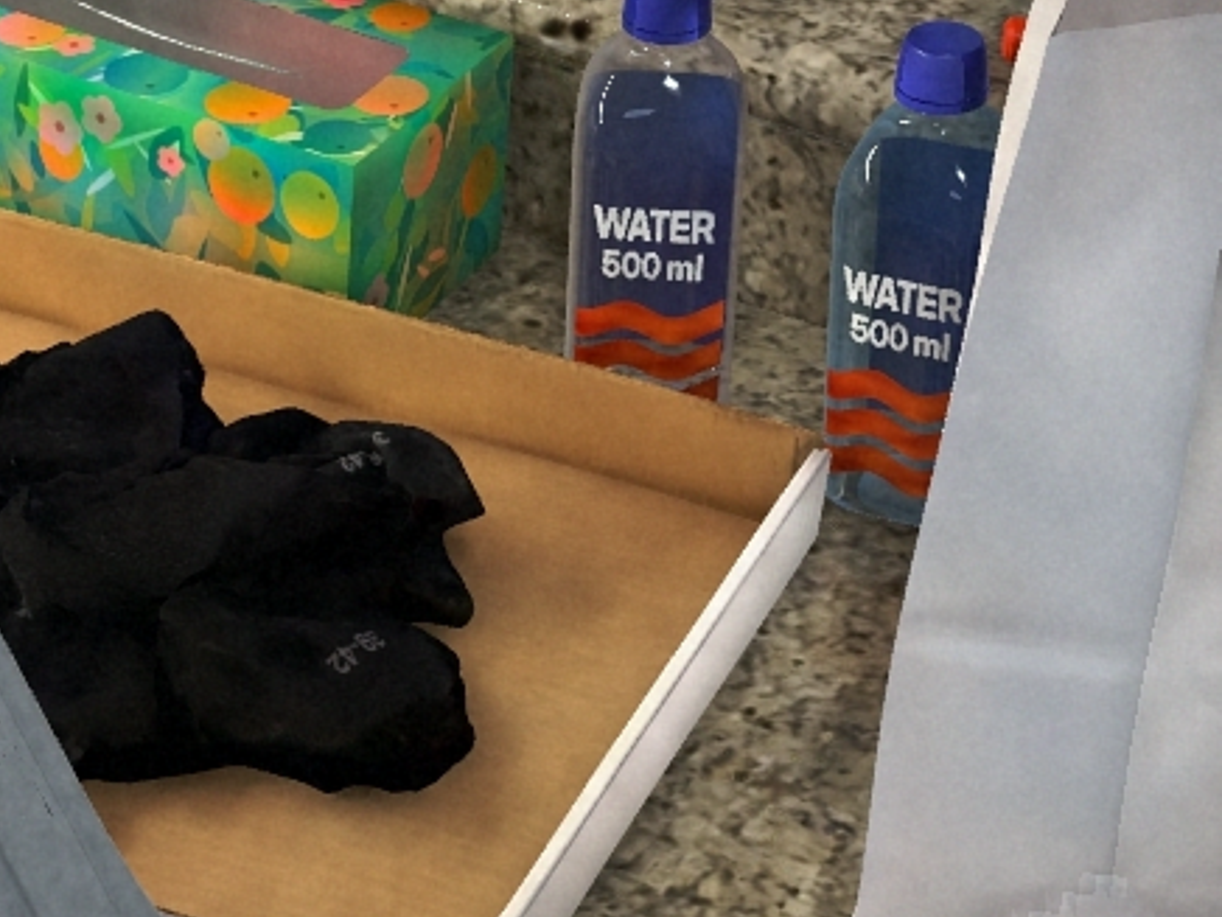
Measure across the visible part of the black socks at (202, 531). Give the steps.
True size ≈ 15.7 cm
Edges: (17, 545), (476, 512)
Size in the image = sqrt((476 - 17)^2 + (545 - 512)^2) = 460 px
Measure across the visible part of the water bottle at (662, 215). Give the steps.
True size ≈ 5.8 cm
Edges: (572, 210), (739, 221)
Size in the image = sqrt((739 - 572)^2 + (221 - 210)^2) = 167 px
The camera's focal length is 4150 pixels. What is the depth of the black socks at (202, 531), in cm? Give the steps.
Depth = focal length * true size / size in the image = 4150 * 15.7 / 460 = 141.6 cm
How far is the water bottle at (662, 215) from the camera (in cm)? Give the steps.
Depth = focal length * true size / size in the image = 4150 * 5.8 / 167 = 144.1 cm
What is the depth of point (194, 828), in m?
1.320
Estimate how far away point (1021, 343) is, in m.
1.116
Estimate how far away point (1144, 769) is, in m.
1.186
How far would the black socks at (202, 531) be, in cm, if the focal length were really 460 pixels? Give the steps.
Depth = focal length * true size / size in the image = 460 * 15.7 / 460 = 15.7 cm
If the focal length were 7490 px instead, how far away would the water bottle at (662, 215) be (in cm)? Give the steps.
Depth = focal length * true size / size in the image = 7490 * 5.8 / 167 = 260.1 cm
